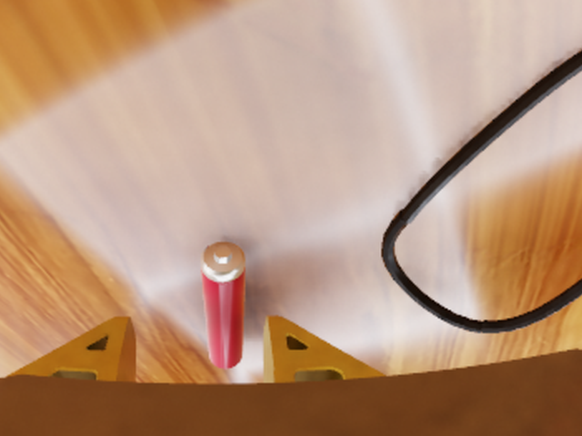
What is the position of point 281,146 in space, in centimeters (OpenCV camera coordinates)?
(-0.2, -1.4, 9.5)

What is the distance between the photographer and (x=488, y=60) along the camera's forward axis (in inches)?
3.30

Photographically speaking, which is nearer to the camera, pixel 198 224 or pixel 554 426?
pixel 554 426

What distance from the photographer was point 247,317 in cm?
14.1

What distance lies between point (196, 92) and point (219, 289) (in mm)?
47

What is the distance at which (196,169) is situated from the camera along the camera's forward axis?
98mm

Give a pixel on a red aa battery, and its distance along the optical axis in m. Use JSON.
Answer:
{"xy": [223, 285], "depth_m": 0.110}

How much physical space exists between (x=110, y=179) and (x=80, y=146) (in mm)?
10

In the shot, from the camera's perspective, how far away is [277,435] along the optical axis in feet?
0.06

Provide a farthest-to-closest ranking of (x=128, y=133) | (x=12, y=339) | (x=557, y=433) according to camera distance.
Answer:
(x=12, y=339)
(x=128, y=133)
(x=557, y=433)

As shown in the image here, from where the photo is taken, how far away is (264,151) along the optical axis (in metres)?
0.10

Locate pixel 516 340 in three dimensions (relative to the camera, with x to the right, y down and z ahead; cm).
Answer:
(8.7, 4.7, 17.1)

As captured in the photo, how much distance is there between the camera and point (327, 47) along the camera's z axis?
0.08 m

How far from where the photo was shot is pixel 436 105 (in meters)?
0.09

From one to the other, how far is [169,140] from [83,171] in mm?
21

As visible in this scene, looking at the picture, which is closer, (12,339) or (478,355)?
(12,339)

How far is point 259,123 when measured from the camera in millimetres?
91
